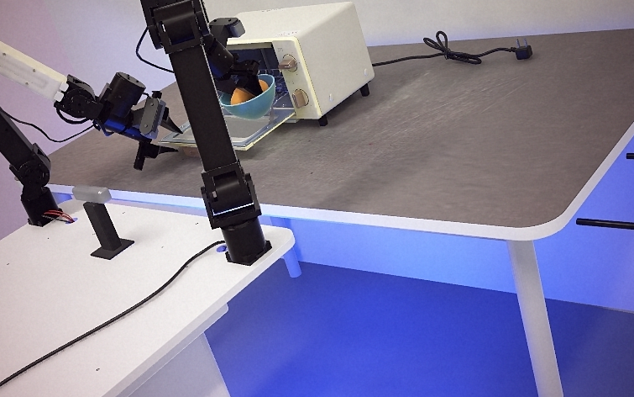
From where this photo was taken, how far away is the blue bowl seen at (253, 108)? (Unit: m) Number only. 1.60
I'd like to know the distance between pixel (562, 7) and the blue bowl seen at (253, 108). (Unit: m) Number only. 0.73
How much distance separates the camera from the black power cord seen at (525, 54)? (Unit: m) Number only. 1.73
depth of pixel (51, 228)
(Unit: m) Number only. 1.66
